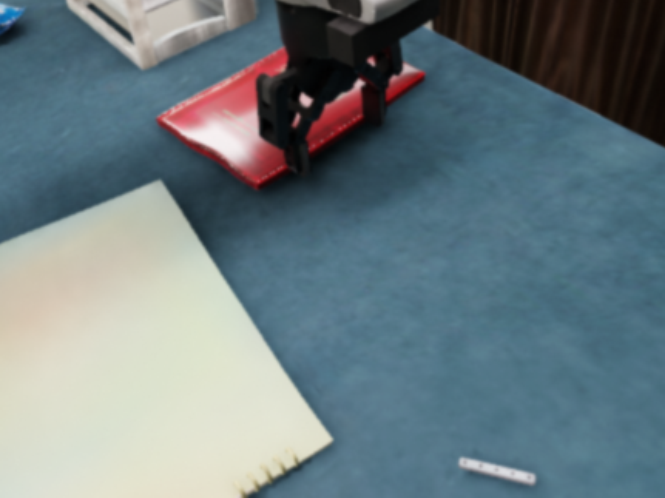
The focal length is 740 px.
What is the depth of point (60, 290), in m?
0.578
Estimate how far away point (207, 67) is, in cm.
80.8
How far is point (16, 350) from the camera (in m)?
0.545
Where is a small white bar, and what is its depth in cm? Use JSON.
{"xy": [479, 469], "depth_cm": 43.9}
